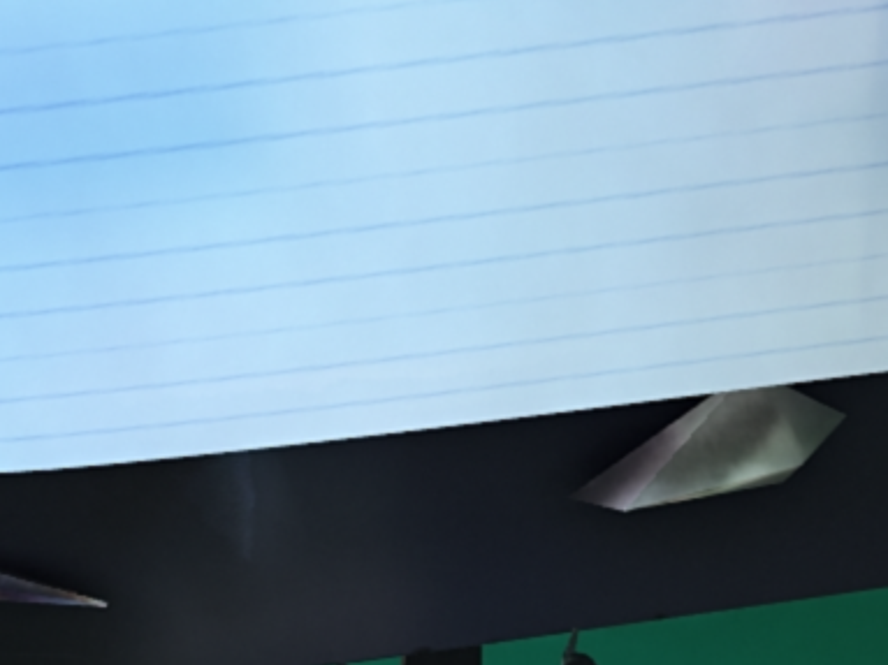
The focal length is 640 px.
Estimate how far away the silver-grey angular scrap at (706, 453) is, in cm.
14.1
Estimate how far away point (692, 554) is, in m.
0.17
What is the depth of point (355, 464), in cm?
15.8
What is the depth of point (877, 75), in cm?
9.2
